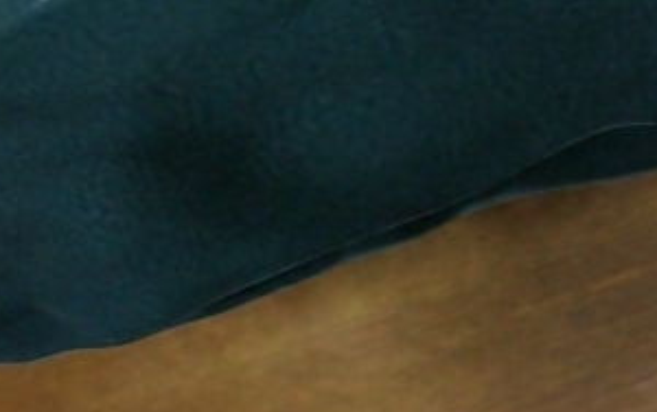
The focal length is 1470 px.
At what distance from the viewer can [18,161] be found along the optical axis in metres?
0.186

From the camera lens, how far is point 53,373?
0.263m

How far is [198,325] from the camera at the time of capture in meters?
0.256

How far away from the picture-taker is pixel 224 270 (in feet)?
0.659

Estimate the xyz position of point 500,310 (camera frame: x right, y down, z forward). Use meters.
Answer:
(0.029, 0.018, 0.255)

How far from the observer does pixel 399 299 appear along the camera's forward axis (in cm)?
25.3

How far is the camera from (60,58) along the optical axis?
0.581 feet

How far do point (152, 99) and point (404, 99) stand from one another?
3.2 centimetres

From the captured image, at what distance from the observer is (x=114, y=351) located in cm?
26.0

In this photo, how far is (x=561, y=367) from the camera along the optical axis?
0.264 meters

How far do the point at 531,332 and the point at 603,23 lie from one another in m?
0.086

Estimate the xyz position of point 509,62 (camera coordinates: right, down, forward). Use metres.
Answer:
(0.023, -0.018, 0.188)

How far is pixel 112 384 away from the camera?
265mm

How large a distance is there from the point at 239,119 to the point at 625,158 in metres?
0.057

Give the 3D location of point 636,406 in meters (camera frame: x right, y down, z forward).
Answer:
(0.056, 0.036, 0.271)

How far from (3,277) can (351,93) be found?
0.056 meters
